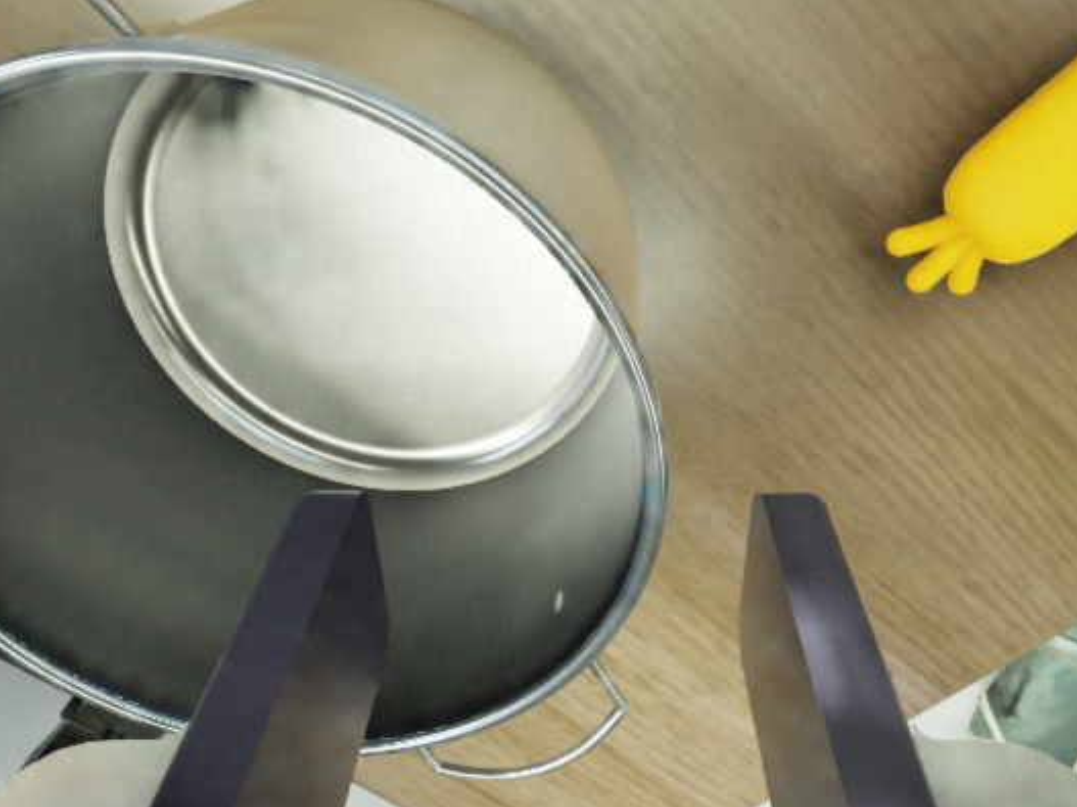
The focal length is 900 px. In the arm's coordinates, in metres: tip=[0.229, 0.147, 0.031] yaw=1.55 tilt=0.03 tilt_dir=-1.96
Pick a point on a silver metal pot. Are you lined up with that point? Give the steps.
Silver metal pot: pixel (381, 313)
Going straight down, the gripper lands at: (590, 277)
Error right in the image ≈ -0.038 m
Error up in the image ≈ -0.008 m
Image right, in the arm's axes = (cos(yaw), sin(yaw)) = (cos(1.55), sin(1.55)) = (0.021, 1.000)
Image up, in the arm's axes = (-sin(yaw), cos(yaw)) = (-1.000, 0.021)
Move = error right × image right + error up × image up = -0.038 × (0.021, 1.000) + (-0.008) × (-1.000, 0.021) = (0.007, -0.038) m
Goal = tip + move = (0.229, 0.147) + (0.007, -0.038) = (0.236, 0.109) m
Distance to move = √(0.007² + (-0.038)²) = 0.039 m
Lined up (within 0.02 m)? 0.039 ≥ 0.02, so no
